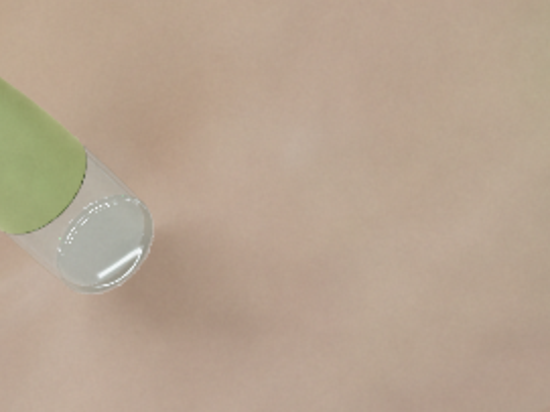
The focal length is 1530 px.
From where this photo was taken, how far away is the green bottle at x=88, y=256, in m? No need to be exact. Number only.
0.93
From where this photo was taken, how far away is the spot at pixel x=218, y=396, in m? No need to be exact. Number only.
0.88
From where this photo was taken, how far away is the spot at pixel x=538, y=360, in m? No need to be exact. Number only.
0.80
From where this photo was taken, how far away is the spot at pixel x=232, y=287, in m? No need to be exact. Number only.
0.92
